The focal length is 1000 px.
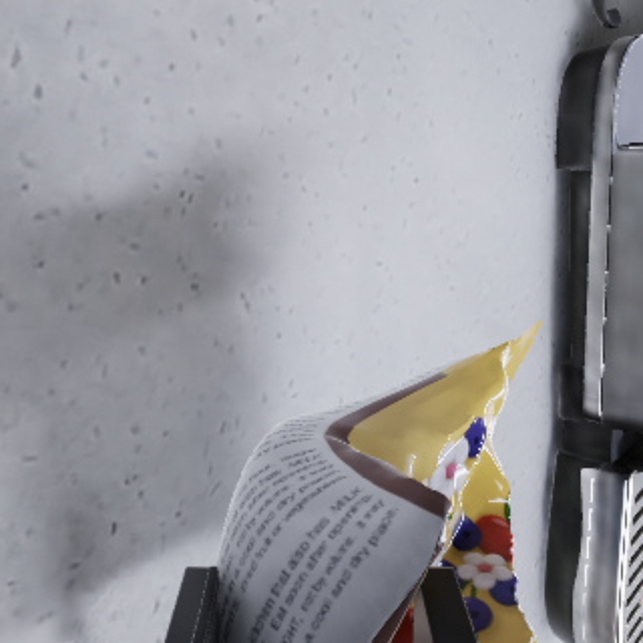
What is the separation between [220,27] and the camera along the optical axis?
283mm

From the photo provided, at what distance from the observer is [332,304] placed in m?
0.345

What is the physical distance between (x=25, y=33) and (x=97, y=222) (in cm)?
4.9

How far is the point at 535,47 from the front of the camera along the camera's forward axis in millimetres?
459

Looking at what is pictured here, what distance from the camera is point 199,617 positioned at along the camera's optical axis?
0.546 ft

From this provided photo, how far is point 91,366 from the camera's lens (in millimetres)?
257

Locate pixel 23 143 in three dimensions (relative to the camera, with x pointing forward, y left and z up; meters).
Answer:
(0.232, 0.069, 0.041)

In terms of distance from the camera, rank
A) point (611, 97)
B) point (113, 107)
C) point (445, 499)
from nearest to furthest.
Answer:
point (445, 499)
point (113, 107)
point (611, 97)

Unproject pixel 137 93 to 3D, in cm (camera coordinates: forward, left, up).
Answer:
(26.0, 4.8, 5.9)

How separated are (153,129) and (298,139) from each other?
6.5 centimetres

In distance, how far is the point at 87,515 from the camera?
26.2 cm

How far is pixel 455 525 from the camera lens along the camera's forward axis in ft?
0.774

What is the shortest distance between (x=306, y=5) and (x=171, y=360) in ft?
0.398

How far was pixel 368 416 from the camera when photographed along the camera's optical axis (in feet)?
0.672

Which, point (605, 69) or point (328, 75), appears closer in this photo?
point (328, 75)

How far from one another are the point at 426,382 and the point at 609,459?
0.315m

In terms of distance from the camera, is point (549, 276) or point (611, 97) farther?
point (549, 276)

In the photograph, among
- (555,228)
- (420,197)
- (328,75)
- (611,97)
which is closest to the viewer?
(328,75)

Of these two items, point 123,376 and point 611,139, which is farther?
point 611,139

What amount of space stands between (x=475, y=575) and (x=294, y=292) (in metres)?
0.126

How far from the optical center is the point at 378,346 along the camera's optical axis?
1.226 feet

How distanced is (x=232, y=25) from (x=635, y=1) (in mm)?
355

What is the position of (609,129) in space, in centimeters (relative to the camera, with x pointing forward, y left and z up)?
(46.6, -13.4, 8.9)
